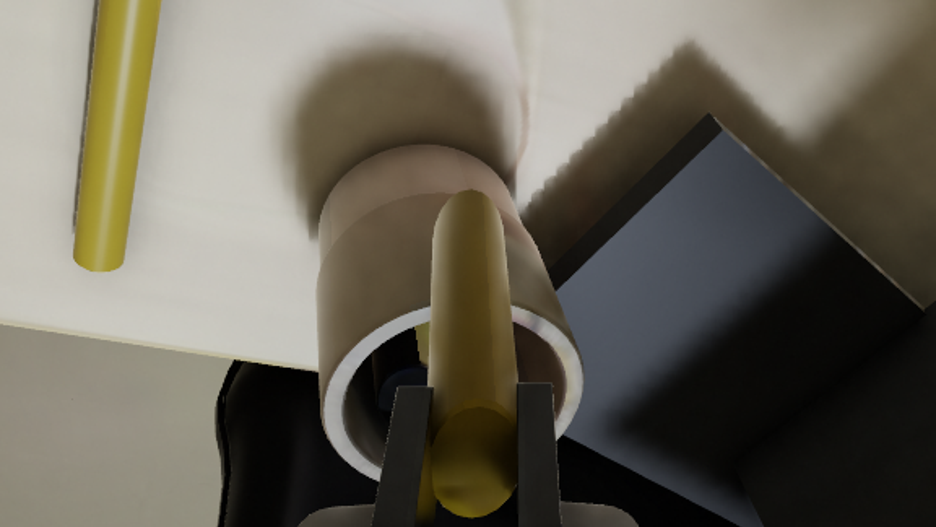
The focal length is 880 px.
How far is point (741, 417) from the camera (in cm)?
43.6
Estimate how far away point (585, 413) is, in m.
0.413
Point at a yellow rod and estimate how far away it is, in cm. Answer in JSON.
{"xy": [104, 158], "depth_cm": 31.9}
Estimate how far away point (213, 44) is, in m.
0.321
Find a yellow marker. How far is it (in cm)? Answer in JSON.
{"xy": [473, 446], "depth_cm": 15.5}
